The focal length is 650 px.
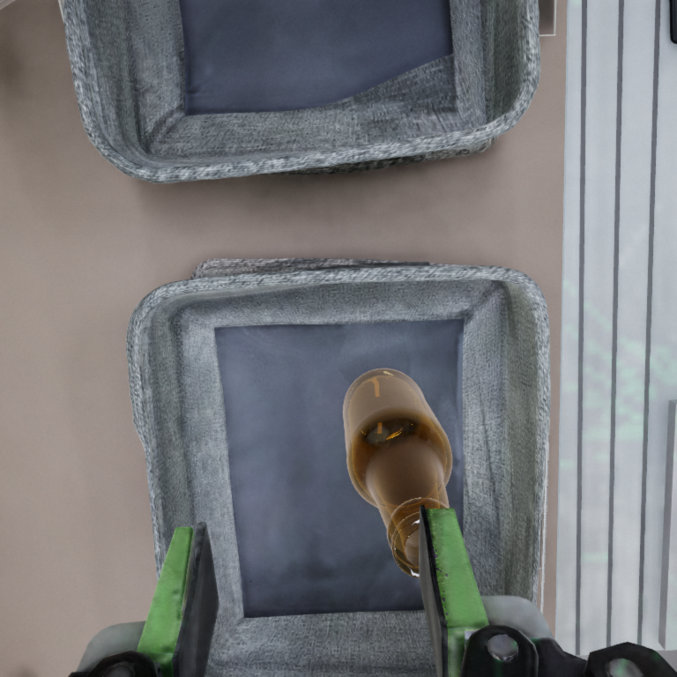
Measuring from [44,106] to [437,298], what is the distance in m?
0.27

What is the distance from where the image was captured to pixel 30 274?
415mm

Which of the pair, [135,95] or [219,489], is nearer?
[135,95]

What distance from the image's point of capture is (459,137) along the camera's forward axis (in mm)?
303

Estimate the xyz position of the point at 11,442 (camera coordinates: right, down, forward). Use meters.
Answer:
(-0.219, 0.069, 0.434)

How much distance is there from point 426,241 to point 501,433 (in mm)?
135

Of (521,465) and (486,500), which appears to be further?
(486,500)

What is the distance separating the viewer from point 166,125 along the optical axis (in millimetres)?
387

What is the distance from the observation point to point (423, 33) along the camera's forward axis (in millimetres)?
390

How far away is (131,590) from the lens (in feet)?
1.49

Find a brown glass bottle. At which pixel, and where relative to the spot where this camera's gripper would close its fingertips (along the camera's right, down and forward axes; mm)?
(408, 438), offset (38, -3, 150)

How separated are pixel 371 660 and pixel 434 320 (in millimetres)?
243

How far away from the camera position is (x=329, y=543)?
0.45 meters

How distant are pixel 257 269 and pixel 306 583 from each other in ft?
0.72

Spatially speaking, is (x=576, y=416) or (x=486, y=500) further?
(x=576, y=416)

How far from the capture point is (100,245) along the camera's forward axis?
0.41 meters

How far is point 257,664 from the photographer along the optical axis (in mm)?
451

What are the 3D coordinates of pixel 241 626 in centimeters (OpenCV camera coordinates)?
(-6.7, 19.9, 44.9)
